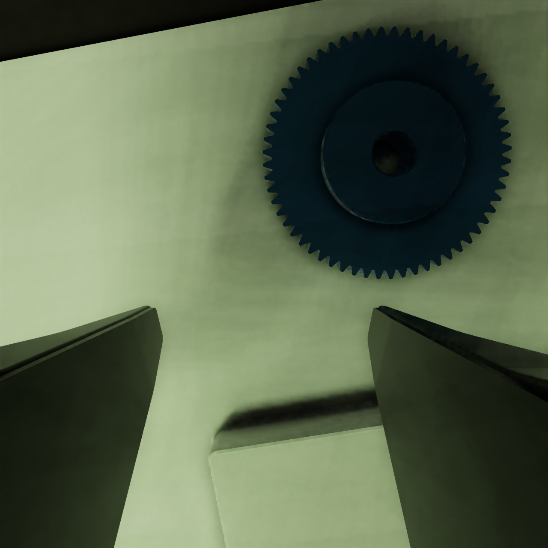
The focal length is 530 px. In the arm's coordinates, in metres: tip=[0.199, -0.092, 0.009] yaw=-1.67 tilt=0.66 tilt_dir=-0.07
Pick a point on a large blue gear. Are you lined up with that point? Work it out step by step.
Large blue gear: at (345, 120)
Going straight down, the gripper lands at: (269, 298)
Offset right in the picture ~ 0.019 m
Offset up in the picture ~ 0.045 m
Picture right, in the arm's axes = (cos(yaw), sin(yaw)) = (cos(-1.67), sin(-1.67)) = (-0.099, -0.995)
Picture up, in the arm's axes = (-sin(yaw), cos(yaw)) = (0.995, -0.099)
Move = offset right * picture right + offset up * picture up = 0.019 * (-0.099, -0.995) + 0.045 * (0.995, -0.099) = (0.043, -0.023) m
Goal = tip + move = (0.199, -0.092) + (0.043, -0.023) = (0.242, -0.115) m
Length of the move = sqrt(0.043**2 + (-0.023)**2) = 0.049 m
Lined up (within 0.02 m)? 0.049 >= 0.02, so no
